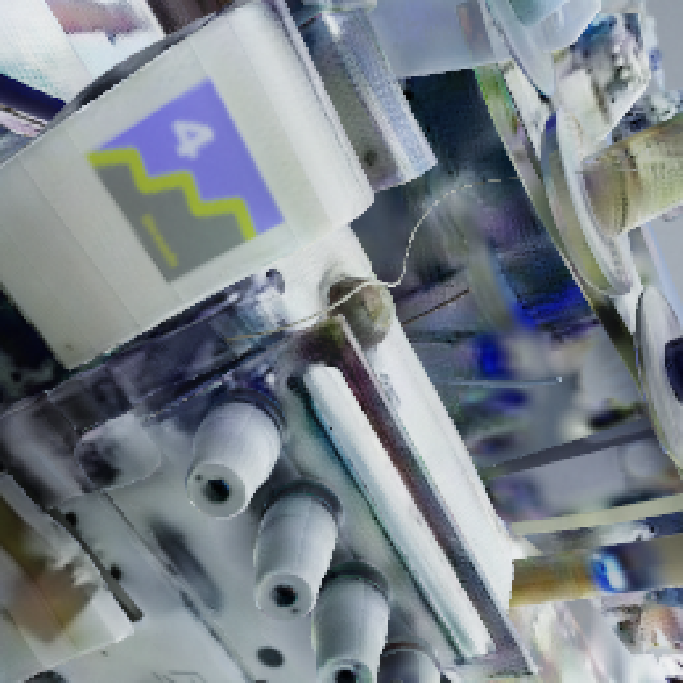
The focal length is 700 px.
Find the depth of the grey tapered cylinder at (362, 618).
I'd say 19.8 cm.
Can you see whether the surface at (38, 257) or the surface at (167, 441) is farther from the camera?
Looks like the surface at (167, 441).
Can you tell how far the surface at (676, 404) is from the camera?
I'd estimate 51.4 cm.
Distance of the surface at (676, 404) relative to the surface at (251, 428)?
My estimate is 42.7 cm.
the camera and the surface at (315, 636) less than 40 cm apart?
Yes.
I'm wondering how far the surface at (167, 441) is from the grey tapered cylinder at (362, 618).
Best guess: 8.1 cm.
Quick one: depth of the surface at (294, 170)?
That's 16.6 cm.
